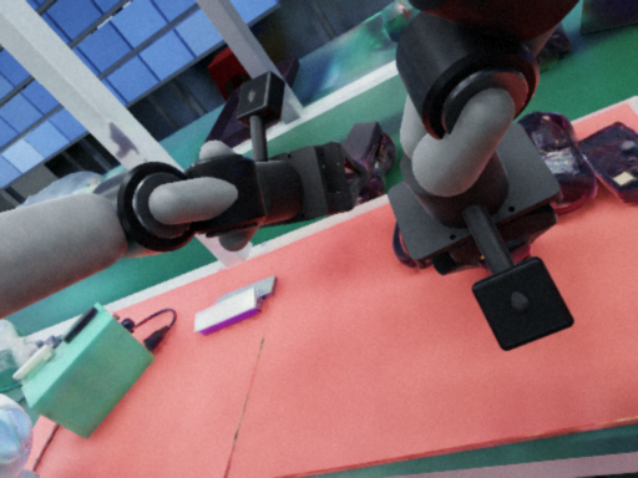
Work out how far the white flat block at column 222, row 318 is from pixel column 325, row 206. 20.8 cm
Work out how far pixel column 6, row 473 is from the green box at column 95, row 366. 15.0 cm
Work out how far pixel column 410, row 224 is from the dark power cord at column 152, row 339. 41.2 cm
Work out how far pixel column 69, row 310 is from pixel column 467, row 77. 94.6 cm
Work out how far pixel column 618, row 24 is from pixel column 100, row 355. 71.9 cm
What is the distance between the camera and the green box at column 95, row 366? 57.8 cm
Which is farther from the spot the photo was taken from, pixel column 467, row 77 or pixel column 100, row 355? pixel column 100, row 355
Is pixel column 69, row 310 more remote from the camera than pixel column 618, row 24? yes
